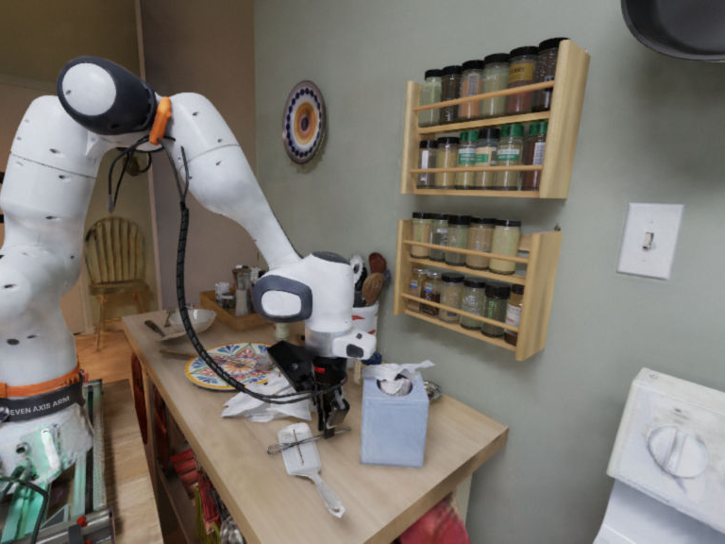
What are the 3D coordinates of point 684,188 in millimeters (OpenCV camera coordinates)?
(474, -123, 541)

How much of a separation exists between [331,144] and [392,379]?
2.556 ft

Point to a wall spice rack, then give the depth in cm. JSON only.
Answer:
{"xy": [565, 135], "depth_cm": 60.2}

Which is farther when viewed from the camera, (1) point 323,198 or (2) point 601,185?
(1) point 323,198

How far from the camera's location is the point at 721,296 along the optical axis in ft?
1.722

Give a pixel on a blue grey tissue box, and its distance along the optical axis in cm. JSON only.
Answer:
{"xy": [395, 428], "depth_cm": 63.6}

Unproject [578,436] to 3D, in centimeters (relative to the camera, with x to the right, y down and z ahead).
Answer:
(40.7, 31.2, 69.2)

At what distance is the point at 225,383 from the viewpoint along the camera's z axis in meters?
0.861

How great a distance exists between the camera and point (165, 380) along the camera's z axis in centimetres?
89.6

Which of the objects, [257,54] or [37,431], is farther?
[257,54]

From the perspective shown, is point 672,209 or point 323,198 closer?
point 672,209

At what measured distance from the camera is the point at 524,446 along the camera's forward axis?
774 millimetres

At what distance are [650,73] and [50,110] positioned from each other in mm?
905

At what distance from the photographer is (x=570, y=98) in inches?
23.12

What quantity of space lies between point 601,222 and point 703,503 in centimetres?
40.5

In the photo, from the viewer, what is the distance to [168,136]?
556mm

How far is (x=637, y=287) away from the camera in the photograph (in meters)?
0.597

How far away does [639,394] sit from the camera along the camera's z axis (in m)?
0.493

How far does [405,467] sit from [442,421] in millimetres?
171
